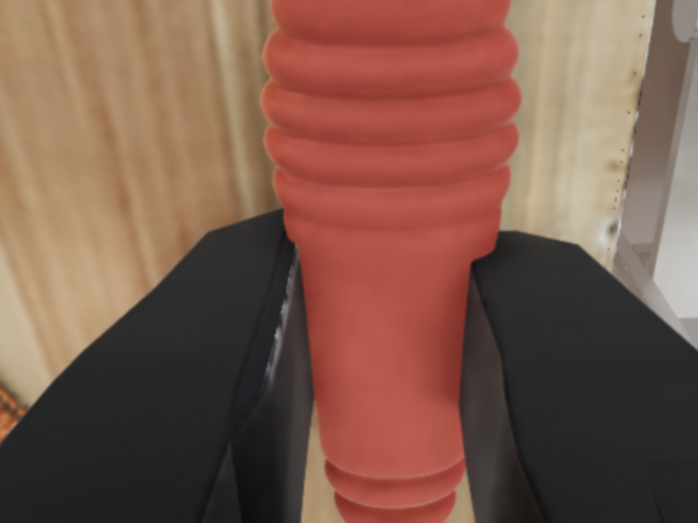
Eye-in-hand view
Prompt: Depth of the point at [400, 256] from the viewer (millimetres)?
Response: 65 mm

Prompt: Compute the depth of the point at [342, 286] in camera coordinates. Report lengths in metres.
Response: 0.068 m

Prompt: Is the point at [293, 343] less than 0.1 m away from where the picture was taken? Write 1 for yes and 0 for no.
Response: 1

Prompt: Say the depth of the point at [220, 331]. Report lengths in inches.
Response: 2.1 in

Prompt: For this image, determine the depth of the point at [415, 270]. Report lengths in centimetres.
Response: 6.6 cm

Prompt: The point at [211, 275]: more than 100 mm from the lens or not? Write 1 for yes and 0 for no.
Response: 0

